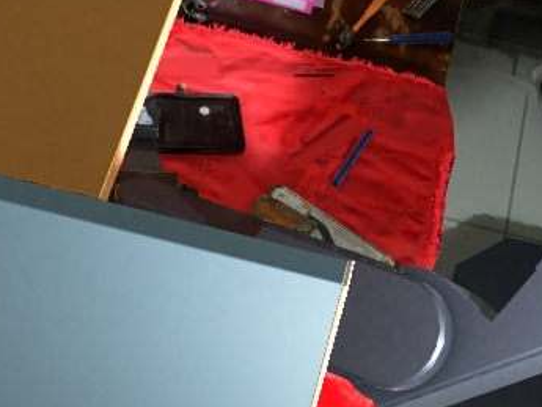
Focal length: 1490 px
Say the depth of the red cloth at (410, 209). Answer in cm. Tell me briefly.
Roughly 152 centimeters from the viewpoint.
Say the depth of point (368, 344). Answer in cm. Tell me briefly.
Roughly 103 centimeters from the viewpoint.
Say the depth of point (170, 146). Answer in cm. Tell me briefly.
Roughly 152 centimeters from the viewpoint.
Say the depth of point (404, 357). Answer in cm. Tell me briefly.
Roughly 101 centimeters from the viewpoint.
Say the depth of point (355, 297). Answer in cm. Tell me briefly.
Roughly 104 centimeters from the viewpoint.
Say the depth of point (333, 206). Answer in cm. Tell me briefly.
Roughly 150 centimeters from the viewpoint.
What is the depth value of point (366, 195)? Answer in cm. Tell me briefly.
Around 152 centimeters.
